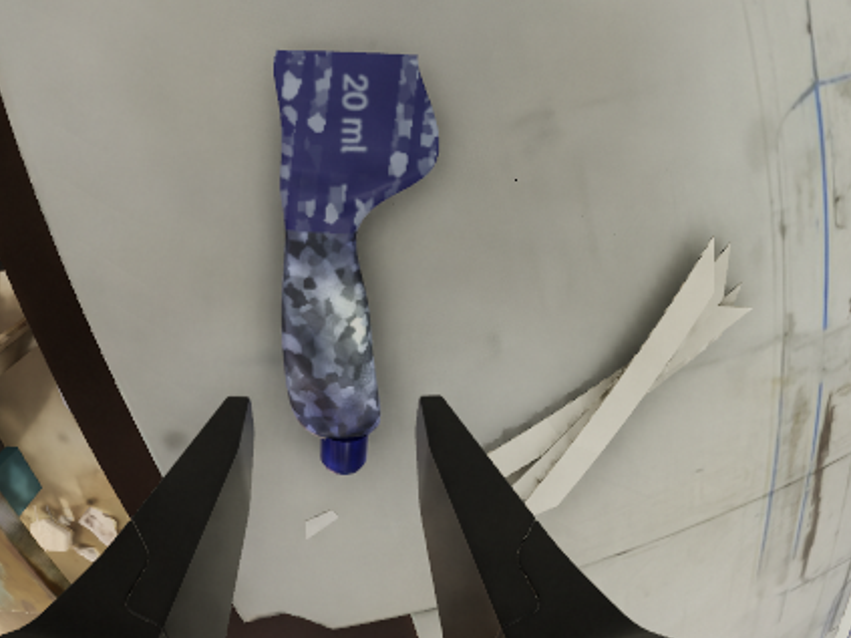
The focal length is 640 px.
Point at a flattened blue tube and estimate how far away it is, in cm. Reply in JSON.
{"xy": [377, 105], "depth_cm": 12.4}
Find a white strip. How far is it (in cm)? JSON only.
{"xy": [588, 453], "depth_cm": 14.5}
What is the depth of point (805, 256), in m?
0.137
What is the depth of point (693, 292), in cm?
13.3
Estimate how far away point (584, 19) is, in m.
0.122
